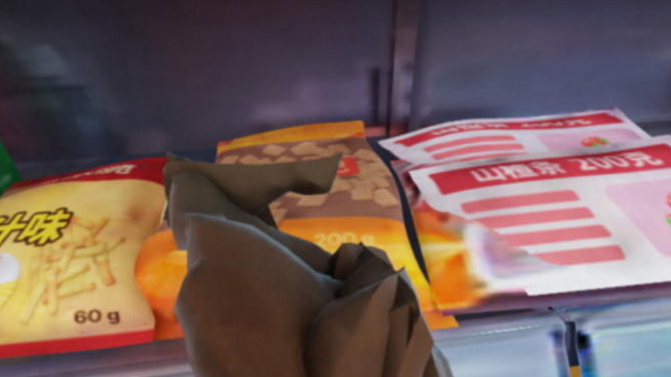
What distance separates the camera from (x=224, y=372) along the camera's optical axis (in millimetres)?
36

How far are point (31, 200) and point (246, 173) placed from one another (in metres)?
0.233

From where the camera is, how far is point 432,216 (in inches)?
8.68

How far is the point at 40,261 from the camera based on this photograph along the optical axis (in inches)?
7.32

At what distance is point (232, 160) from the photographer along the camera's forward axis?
319mm

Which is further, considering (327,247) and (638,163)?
(638,163)

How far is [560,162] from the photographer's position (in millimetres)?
258

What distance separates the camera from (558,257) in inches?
7.80

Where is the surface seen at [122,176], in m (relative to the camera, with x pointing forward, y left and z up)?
(0.256, 0.178, 0.010)

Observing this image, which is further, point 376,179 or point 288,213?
point 376,179

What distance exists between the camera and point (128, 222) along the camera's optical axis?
219mm

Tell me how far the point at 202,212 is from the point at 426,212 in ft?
0.569

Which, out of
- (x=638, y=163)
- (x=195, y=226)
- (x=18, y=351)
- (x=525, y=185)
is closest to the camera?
(x=195, y=226)

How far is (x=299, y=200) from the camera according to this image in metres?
0.238

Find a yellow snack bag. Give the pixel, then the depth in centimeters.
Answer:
[27,253], 19.0 centimeters

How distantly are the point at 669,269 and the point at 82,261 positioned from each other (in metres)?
0.363

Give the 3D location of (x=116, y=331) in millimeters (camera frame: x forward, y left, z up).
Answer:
(168, 121, -79)

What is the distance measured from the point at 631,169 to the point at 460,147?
126mm
